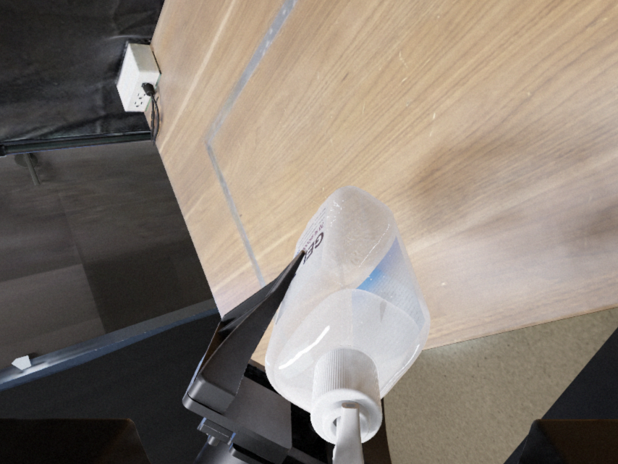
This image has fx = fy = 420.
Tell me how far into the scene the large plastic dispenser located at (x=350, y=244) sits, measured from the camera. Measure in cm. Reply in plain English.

Close to 24 centimeters.

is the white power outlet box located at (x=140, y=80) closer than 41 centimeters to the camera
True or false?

false

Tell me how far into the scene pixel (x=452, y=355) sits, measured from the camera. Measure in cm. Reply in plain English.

Its depth is about 154 centimeters.

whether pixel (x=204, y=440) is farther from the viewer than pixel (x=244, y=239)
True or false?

true

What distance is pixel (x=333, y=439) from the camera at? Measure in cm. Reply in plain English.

It's 17 centimeters away.

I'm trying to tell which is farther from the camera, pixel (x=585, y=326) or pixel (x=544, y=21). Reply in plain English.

The more distant is pixel (x=585, y=326).

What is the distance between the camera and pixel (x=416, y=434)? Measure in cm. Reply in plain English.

Depth: 177 centimeters.

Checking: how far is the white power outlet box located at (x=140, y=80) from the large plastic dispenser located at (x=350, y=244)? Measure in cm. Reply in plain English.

That's roughly 81 centimeters.

